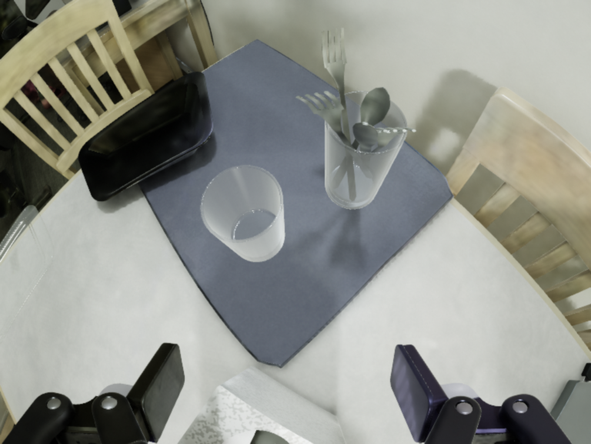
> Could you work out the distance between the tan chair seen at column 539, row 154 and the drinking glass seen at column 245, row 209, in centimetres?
Estimated: 35.8 cm.
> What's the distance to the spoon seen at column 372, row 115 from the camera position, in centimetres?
It's 27.9 cm away.
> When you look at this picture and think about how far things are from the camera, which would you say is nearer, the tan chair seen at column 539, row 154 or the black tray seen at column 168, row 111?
The tan chair is the nearer one.
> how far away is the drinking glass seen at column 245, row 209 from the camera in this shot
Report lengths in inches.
The depth is 13.7 in.
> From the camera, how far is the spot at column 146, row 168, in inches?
Estimated at 15.6 in.
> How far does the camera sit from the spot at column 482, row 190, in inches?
Close to 20.0 in.
